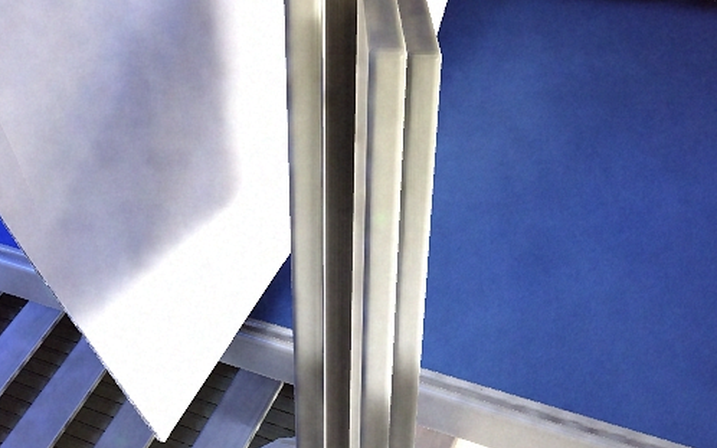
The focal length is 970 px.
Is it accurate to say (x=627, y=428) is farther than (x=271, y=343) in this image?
No

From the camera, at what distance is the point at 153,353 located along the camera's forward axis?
1.357 ft

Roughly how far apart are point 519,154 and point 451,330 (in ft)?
0.432

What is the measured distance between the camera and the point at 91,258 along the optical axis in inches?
14.52

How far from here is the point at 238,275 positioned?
18.31 inches

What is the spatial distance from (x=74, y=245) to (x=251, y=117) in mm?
120

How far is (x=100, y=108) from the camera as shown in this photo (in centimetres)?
35.6

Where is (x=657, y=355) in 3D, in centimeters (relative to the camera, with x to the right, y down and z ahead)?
(13.8, 6.0, 45.4)

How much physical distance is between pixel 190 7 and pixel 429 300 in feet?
0.631

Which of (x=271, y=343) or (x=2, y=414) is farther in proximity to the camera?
(x=2, y=414)

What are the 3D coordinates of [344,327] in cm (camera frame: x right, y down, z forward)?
(-0.2, 1.6, 14.7)

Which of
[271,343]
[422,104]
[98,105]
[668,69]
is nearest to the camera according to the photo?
[422,104]

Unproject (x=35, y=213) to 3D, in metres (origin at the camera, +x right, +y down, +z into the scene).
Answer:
(-0.114, -0.004, 0.338)

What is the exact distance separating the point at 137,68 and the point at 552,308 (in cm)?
23.4

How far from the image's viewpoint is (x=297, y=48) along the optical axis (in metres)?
0.106

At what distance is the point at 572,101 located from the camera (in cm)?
58.7

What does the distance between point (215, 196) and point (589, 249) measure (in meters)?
0.197

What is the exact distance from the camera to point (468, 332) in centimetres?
47.5

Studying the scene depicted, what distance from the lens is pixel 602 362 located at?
455 millimetres

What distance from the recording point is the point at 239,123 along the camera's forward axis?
0.441 m

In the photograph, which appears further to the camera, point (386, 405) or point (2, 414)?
point (2, 414)

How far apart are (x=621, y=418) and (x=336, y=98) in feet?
1.132

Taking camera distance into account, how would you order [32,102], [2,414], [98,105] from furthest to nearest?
[2,414] > [98,105] > [32,102]
